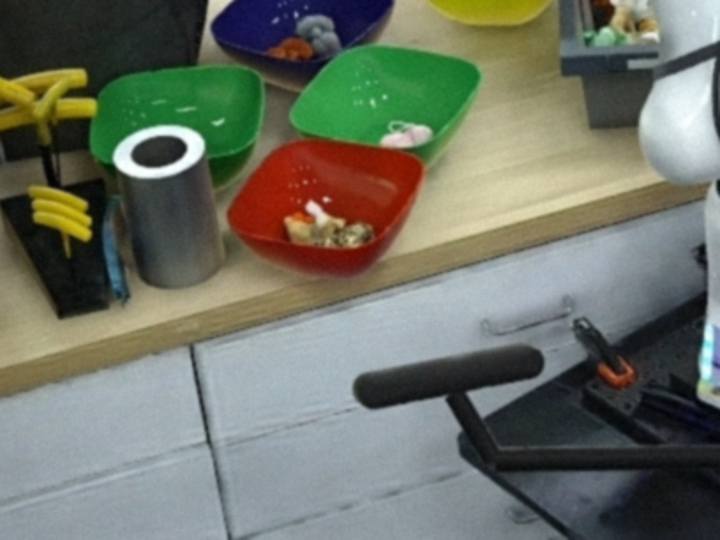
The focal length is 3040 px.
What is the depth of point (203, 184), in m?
3.37
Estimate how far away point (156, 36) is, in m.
3.67
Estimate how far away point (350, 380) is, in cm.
349.7
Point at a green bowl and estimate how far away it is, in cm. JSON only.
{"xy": [394, 82], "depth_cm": 364.4}
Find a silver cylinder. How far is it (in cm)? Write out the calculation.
Pixel: (168, 237)
Edges: (154, 127), (186, 287)
Size in the image = √((186 − 154)² + (287 − 127)²) = 163 px
Physical size ≈ 18.3 cm
Distance from the camera = focal length × physical size ÷ size in the image = 3040 × 18.3 ÷ 163 = 341.3 cm
